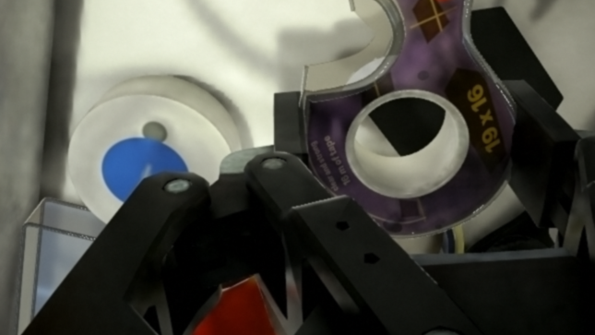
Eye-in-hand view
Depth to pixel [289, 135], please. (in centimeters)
13.9 centimeters

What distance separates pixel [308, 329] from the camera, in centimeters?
8.9 centimeters

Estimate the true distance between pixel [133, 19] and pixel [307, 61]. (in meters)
0.061 meters

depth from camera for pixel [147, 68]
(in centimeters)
21.8 centimeters

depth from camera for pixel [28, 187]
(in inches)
8.9 inches

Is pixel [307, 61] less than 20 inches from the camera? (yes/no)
yes

